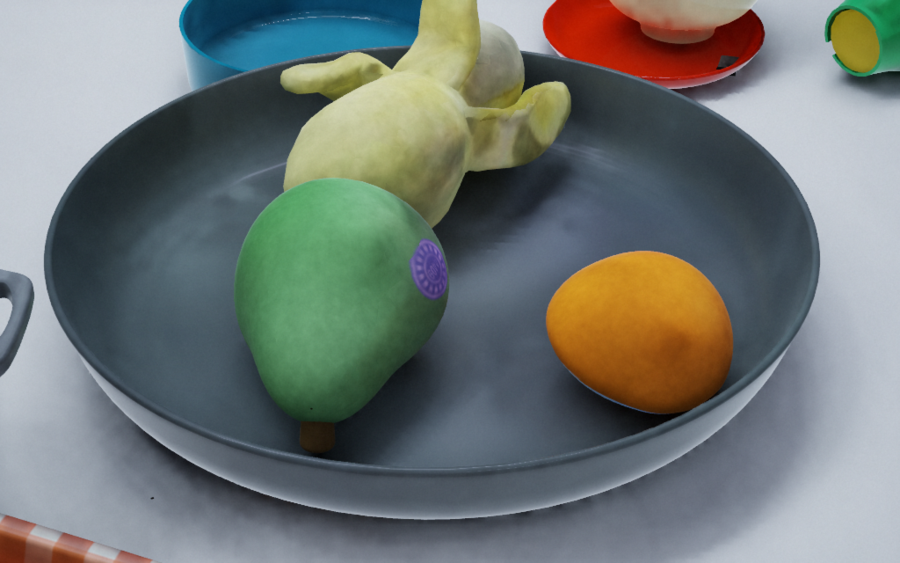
How wide is the green pear-shaped toy at x=301, y=320, for grasping purposes?
[1] 175 millimetres [2] 62 millimetres [3] 37 millimetres [4] 104 millimetres
=> [2] 62 millimetres
